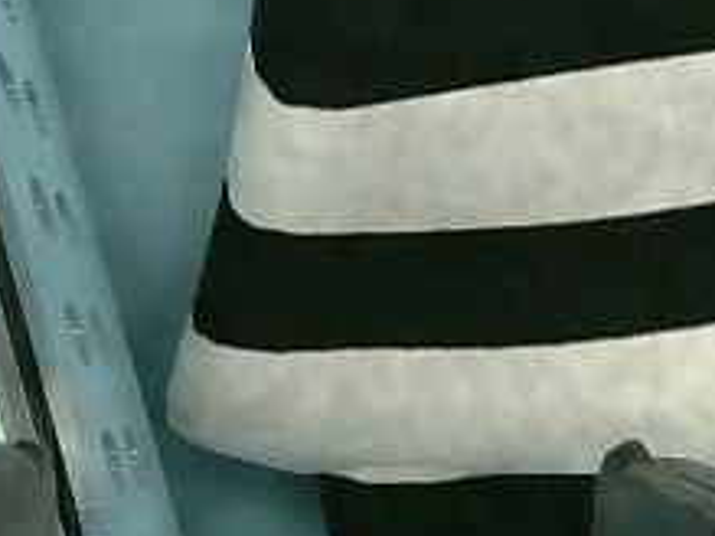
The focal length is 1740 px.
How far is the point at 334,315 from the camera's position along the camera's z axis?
222mm

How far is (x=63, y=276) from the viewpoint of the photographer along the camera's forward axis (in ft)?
0.674

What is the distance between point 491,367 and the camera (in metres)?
0.220

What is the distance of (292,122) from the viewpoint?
0.216m

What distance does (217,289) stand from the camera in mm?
225

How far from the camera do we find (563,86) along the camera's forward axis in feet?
0.704

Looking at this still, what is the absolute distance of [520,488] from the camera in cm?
22.5

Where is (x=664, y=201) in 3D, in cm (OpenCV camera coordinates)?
(3.9, -0.9, 22.2)

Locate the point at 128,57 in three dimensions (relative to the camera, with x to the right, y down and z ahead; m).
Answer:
(-0.032, -0.030, 0.245)

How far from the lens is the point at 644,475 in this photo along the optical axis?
101mm

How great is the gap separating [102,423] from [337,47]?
2.09 inches

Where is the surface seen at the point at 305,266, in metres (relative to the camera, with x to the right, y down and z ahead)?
(-0.007, 0.000, 0.222)

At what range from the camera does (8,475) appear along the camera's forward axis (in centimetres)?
10.1
